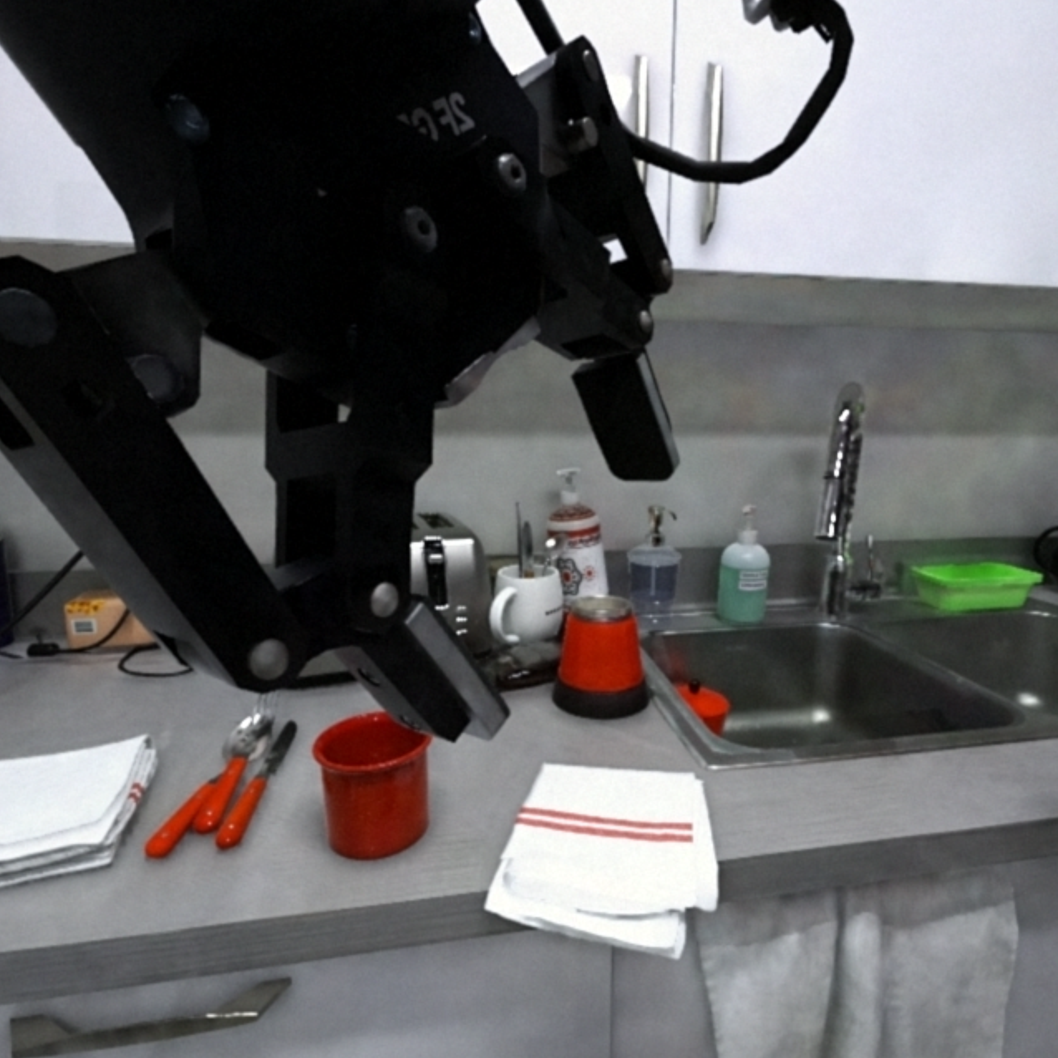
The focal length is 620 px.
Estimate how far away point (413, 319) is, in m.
0.10
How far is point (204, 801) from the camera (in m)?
0.53
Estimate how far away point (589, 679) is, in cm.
69.6
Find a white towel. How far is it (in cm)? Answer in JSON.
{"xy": [599, 874], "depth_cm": 44.8}
